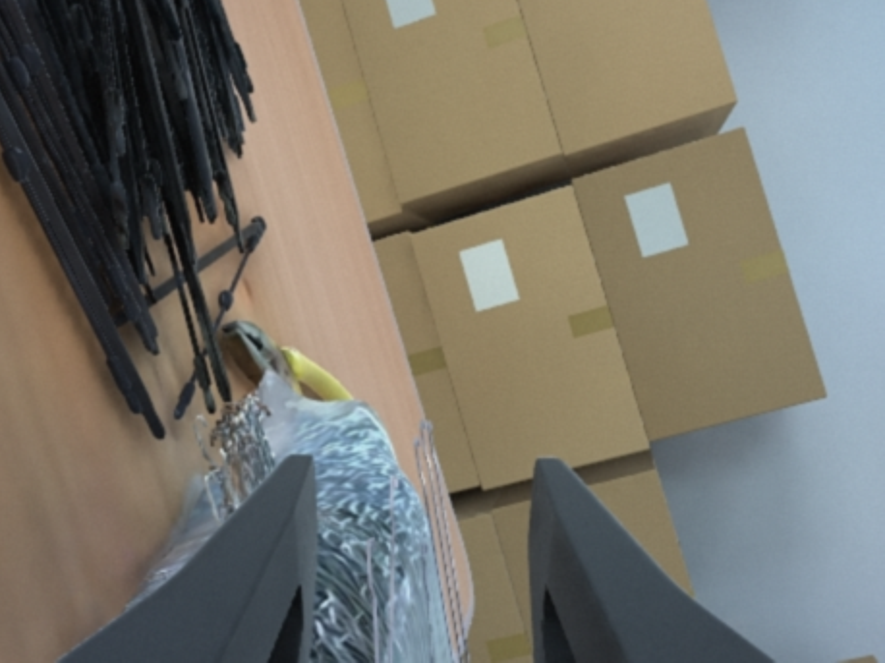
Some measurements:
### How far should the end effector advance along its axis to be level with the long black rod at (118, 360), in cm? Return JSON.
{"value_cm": 18.3}

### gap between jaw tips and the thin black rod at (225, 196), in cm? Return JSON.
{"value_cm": 29.9}

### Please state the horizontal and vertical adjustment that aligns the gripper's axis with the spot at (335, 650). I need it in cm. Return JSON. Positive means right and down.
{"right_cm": -2.1, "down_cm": 13.4}

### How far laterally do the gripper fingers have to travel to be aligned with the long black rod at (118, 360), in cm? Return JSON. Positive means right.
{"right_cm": -10.0}

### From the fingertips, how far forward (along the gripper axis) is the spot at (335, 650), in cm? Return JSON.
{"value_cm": 8.9}

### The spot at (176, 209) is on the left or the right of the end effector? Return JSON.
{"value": "left"}

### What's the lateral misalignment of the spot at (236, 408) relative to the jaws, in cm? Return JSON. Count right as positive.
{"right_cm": -4.9}

